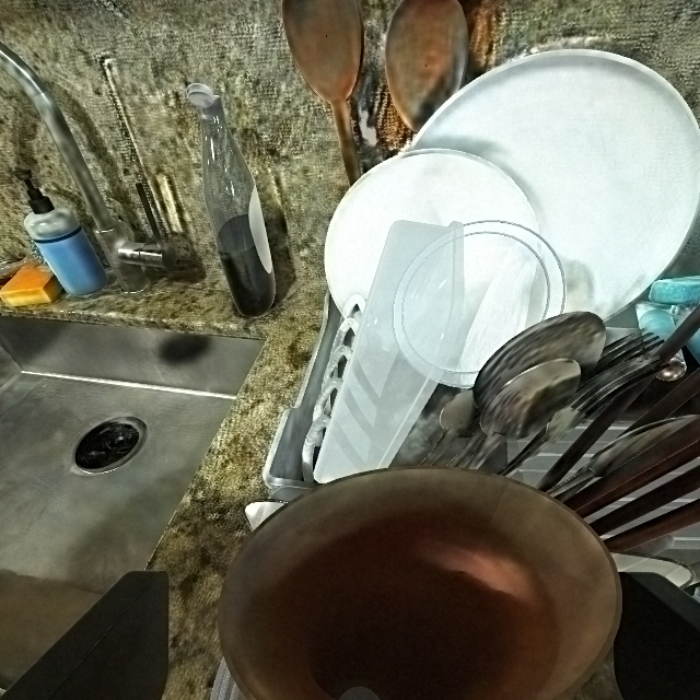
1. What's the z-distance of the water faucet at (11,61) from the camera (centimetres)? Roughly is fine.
43 centimetres
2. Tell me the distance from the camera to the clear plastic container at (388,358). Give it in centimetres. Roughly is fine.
20 centimetres
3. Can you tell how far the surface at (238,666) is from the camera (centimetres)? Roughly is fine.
5 centimetres
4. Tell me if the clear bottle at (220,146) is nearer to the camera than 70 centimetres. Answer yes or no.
yes
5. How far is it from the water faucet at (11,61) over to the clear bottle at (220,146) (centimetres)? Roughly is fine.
24 centimetres
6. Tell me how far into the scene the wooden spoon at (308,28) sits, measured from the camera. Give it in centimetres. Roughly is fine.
36 centimetres
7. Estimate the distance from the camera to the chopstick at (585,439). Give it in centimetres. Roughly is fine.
20 centimetres
